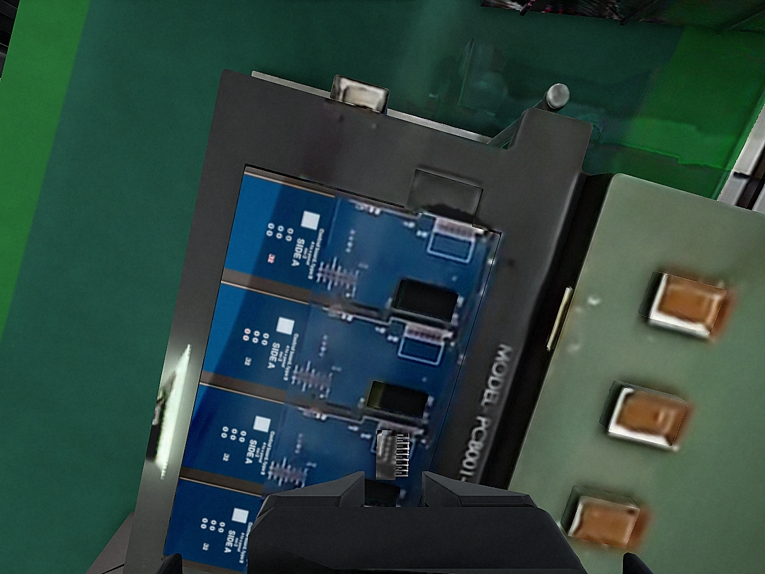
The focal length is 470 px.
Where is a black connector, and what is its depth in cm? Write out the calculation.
Position in the image: (387, 457)
Edges: (391, 480), (393, 430)
Apparent size = √((393 − 391)² + (480 − 430)²) = 50 px
Physical size ≈ 2.2 cm
Distance from the camera = focal length × physical size / apparent size = 470 × 2.2 / 50 = 20.7 cm
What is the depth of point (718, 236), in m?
0.174
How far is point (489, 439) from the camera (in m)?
0.209
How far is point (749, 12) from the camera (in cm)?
26.2
